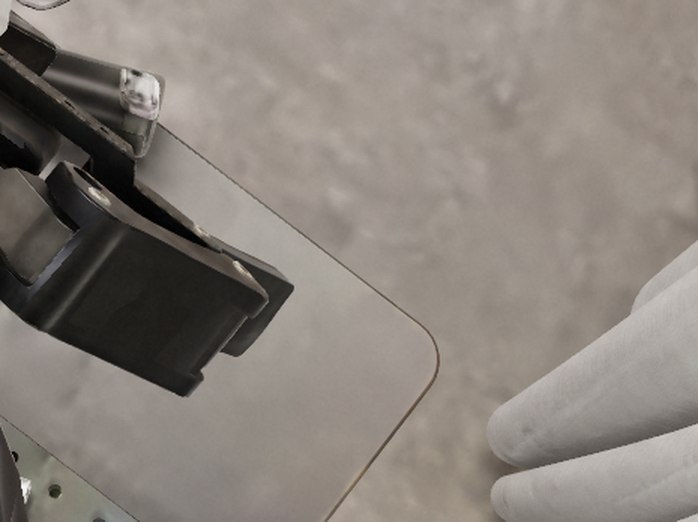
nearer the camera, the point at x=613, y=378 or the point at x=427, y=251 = point at x=613, y=378
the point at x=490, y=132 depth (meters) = 2.1
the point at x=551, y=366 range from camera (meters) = 2.1
